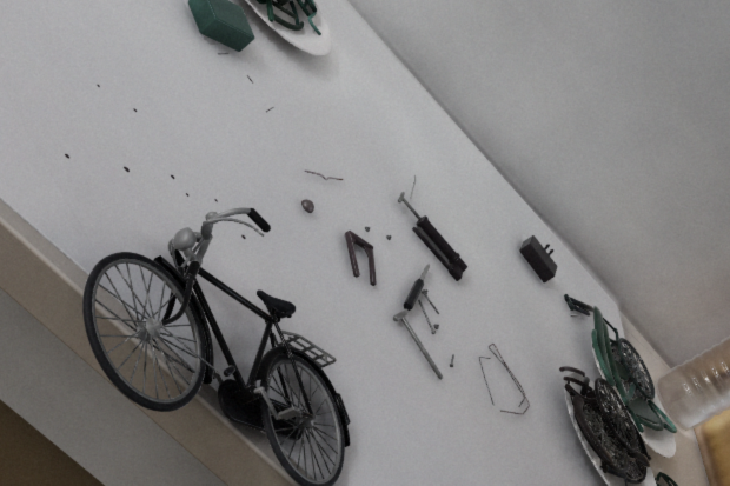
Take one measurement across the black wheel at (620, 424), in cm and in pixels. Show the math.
Physical size ~ 6.6 cm
Edge pixels: (597, 377), (634, 452)
Apparent size = sqrt((634 - 597)**2 + (452 - 377)**2) = 84 px
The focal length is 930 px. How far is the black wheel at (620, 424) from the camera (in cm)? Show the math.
Distance from the camera = focal length * physical size / apparent size = 930 * 6.6 / 84 = 73.1 cm
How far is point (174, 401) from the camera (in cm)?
37.0
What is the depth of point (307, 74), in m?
0.75
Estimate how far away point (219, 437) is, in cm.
43.1
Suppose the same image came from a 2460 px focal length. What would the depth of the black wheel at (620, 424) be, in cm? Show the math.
Distance from the camera = focal length * physical size / apparent size = 2460 * 6.6 / 84 = 193.3 cm
